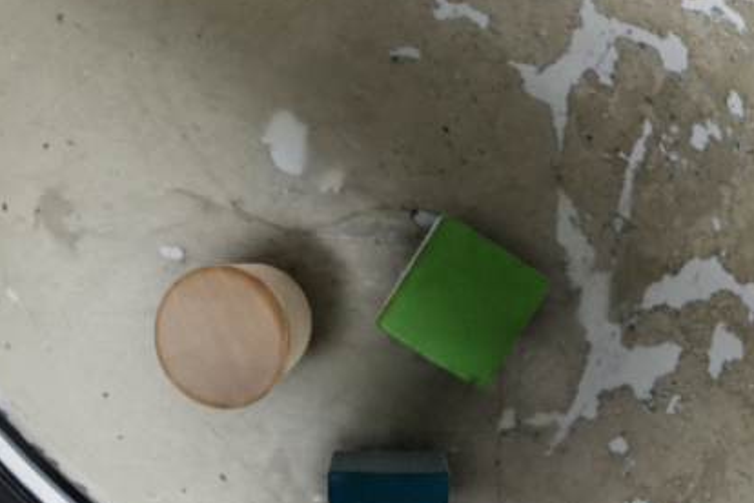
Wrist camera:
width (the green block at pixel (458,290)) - 29 mm
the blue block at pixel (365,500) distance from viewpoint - 106 mm
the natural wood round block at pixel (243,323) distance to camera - 90 mm
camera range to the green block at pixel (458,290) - 104 mm
